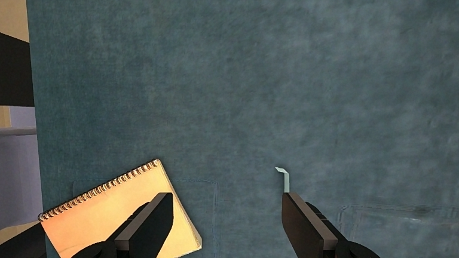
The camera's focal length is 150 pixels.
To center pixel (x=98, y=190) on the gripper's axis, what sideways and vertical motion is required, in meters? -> Left by 0.196 m / down by 0.057 m
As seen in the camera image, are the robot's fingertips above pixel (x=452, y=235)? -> Yes
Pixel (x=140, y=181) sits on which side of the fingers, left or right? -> Left
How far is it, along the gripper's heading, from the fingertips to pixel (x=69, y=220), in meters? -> About 0.139 m
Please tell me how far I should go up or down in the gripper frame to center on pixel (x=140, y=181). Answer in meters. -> Down by 0.044 m
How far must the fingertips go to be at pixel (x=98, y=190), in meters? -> About 0.245 m
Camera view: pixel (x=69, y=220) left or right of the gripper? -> Left
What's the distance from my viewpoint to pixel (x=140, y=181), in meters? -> About 0.234 m
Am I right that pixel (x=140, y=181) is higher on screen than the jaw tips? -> Yes
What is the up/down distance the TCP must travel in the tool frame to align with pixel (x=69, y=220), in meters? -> Down by 0.107 m
